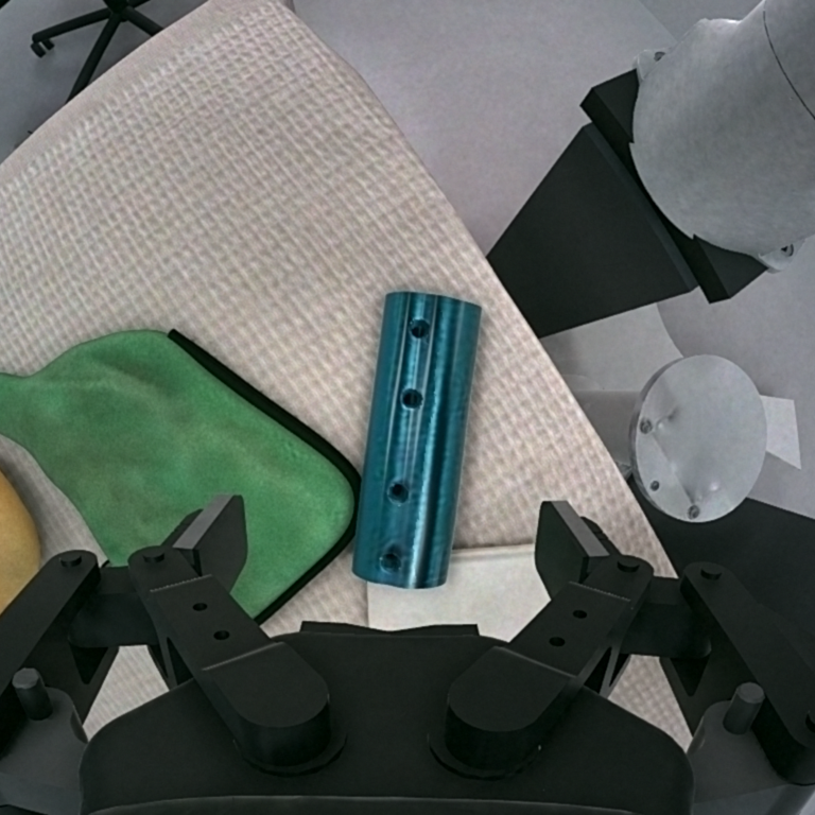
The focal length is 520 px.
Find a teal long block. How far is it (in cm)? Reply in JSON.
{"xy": [414, 388], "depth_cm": 29.6}
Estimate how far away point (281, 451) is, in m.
0.31
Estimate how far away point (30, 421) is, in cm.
30.3
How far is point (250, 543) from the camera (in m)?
0.31
